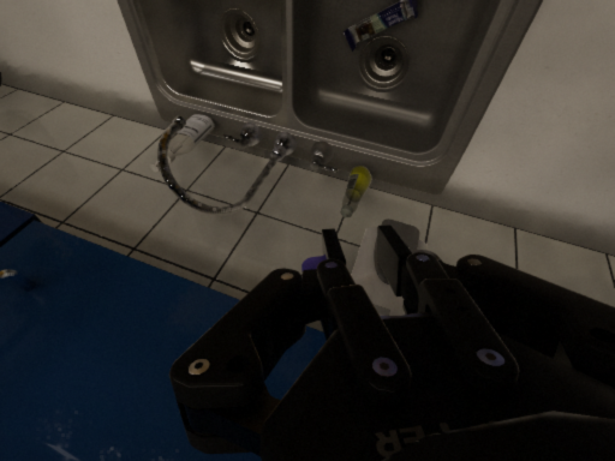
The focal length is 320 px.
(1) What is the true 3D distance from the faucet spout at (225, 210) to the spot at pixel (225, 389), in centimeters? Write numbers in words.
Solution: sixty centimetres
(2) What is the true 3D distance from the bottle at (352, 196) to the snack bar at (402, 9), in centimeters? Write numbers in words.
Solution: thirty-nine centimetres
(3) What is the true 3D distance from the spot at pixel (567, 19) to the spot at pixel (215, 282), in centimeters? Write numbers in words.
Solution: seventy-five centimetres
(4) What is the true 3D distance from the spot at pixel (46, 144) to the spot at pixel (412, 143), in centimeters? Write numbers in words.
Solution: one hundred two centimetres
(5) What is the true 3D distance from the spot at pixel (320, 123) to the spot at pixel (538, 364), in centimeters? Write numbers in words.
Solution: seventy-nine centimetres
(6) please estimate depth for the faucet spout at (225, 210)
Use centimeters. Write numbers in words.
Solution: sixty-six centimetres
(7) the spot at pixel (225, 389) or the bottle at (352, 196) nearer to camera
Solution: the spot at pixel (225, 389)
